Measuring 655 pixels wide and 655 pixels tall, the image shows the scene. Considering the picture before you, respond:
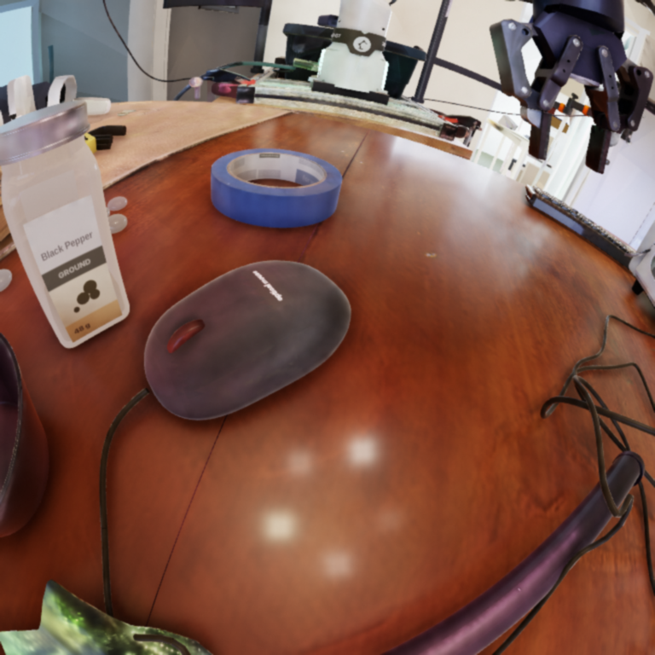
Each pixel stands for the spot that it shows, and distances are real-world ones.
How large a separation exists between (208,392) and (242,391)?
0.013m

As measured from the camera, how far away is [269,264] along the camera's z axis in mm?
148

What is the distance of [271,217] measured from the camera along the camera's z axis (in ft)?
0.719

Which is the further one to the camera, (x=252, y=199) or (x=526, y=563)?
(x=252, y=199)

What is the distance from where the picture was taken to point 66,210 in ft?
0.302

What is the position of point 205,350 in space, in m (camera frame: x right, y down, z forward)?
(-0.045, 0.008, 0.116)

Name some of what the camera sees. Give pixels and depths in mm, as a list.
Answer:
- black computer mouse [192,343]: 118 mm
- spice jar [49,190]: 82 mm
- usb cable [558,399]: 124 mm
- blue masking tape [321,181]: 235 mm

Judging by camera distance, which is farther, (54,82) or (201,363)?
(54,82)

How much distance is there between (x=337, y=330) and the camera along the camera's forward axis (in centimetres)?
14.8

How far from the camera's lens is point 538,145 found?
0.595 ft

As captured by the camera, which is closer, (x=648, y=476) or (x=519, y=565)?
(x=519, y=565)

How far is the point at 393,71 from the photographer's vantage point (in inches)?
27.46

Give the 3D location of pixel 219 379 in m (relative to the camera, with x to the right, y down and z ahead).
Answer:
(-0.039, 0.019, 0.115)

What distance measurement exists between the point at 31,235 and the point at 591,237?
61.8 cm

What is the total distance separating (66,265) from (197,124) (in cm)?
41.2

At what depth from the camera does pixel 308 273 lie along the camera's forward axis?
153 millimetres

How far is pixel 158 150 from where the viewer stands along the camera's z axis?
1.022 ft

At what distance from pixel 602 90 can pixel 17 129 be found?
0.334m
